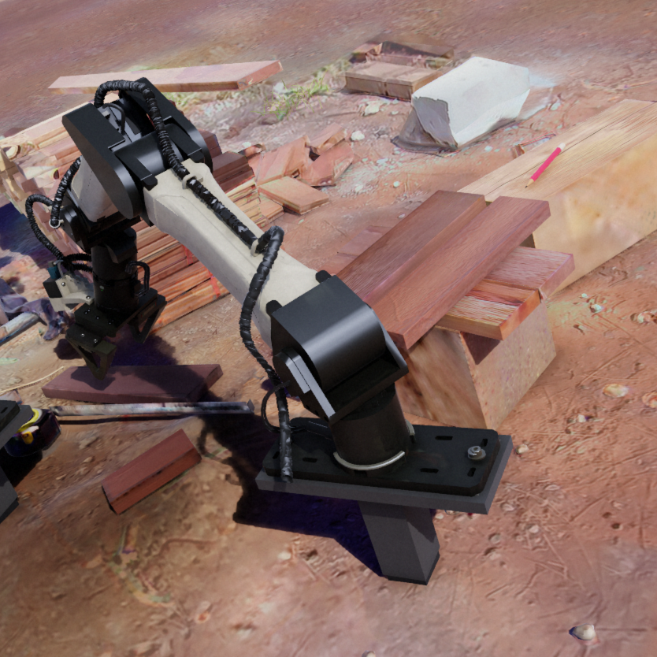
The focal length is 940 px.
Would a 26 centimeters slot accommodate the white block near (465, 102) widthwise?
yes
What's the distance from my viewpoint to the small brown block near (165, 461) in centimetres? Round it.
approximately 107 centimeters
Tell me how far it is between the brown plank near (407, 318) and the small brown block near (165, 461). Answer in centimetres. Round it.
approximately 35 centimeters
